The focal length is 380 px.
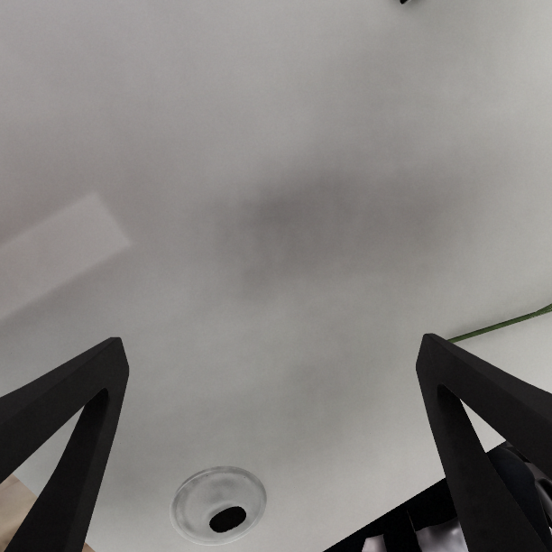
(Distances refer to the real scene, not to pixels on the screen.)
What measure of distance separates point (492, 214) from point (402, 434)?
17.1 cm

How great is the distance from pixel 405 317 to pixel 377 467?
12.2cm

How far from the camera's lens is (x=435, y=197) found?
0.796ft

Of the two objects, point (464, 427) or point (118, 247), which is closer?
point (464, 427)

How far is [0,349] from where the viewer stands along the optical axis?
0.218 m

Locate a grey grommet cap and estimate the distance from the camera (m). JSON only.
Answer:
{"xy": [216, 500], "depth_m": 0.270}

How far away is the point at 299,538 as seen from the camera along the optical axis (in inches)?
11.62

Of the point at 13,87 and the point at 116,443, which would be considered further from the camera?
the point at 116,443

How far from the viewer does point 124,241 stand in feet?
0.707

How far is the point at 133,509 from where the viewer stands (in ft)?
0.857

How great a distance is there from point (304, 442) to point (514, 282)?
188 mm

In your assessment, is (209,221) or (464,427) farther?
(209,221)

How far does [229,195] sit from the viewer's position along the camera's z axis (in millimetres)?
219

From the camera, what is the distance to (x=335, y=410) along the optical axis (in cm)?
27.1

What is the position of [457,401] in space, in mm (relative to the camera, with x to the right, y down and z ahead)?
(49, 34, 102)

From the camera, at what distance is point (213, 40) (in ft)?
0.650

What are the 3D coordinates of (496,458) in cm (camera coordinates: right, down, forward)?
(42.6, 35.3, 73.1)

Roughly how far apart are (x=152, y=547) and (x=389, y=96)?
34.0cm
